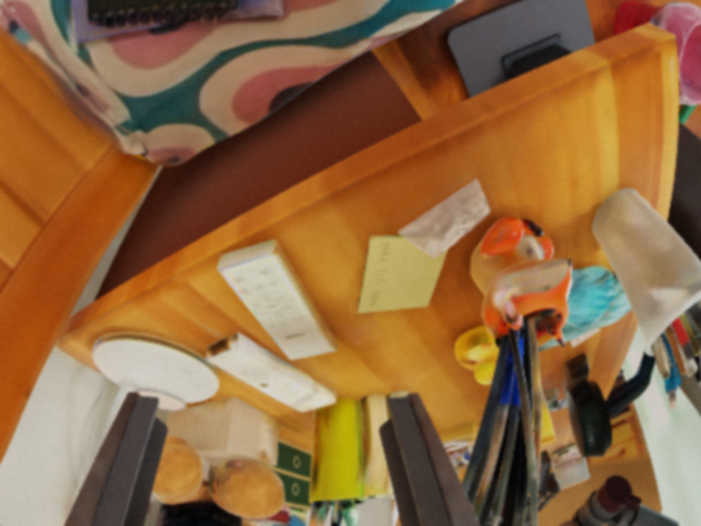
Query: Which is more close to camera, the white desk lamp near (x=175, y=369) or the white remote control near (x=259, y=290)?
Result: the white remote control
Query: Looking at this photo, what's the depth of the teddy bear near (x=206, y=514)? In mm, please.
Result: 365mm
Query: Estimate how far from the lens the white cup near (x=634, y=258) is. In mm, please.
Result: 202mm
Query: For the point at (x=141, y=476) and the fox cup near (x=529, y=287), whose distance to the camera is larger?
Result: the fox cup near (x=529, y=287)
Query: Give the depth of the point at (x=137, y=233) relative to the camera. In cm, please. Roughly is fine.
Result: 45cm
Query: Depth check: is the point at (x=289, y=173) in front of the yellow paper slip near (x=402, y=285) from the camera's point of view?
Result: nope
